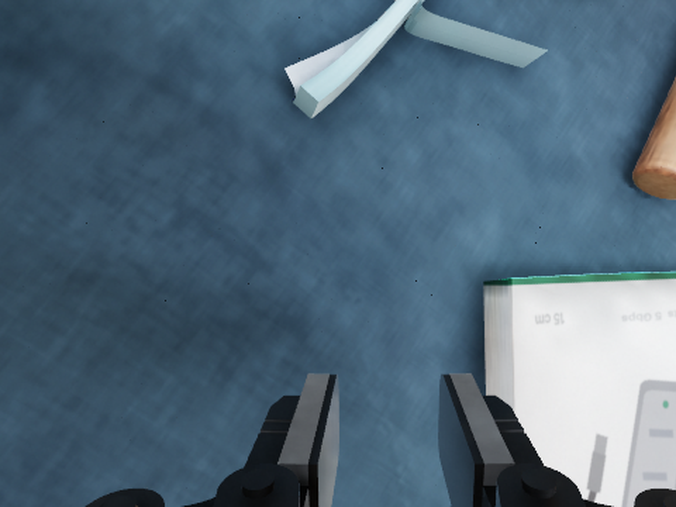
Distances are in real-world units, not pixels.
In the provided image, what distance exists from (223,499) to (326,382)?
0.041m

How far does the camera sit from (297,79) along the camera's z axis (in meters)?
0.188

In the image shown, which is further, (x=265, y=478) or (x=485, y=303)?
(x=485, y=303)

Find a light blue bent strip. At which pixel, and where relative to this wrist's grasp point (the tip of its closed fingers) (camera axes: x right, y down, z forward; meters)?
[469, 38], offset (0.042, -0.126, 0.089)

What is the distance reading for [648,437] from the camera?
196mm

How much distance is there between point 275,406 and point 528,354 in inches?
4.48

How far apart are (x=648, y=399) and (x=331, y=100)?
17.3 cm

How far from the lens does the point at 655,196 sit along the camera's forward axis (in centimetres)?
22.6

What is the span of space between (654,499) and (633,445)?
0.485ft

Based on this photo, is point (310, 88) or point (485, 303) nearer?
point (310, 88)

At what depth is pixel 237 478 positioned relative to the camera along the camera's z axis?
0.263 feet

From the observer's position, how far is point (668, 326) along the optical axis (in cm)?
20.1

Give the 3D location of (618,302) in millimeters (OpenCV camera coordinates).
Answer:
(112, 19, 197)

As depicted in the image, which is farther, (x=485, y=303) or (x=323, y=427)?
(x=485, y=303)

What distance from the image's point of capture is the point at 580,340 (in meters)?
0.192

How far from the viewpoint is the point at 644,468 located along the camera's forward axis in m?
0.195

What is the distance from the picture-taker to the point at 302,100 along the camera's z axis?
7.53 inches

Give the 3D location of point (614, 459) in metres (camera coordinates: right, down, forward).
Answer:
(0.108, 0.080, 0.193)
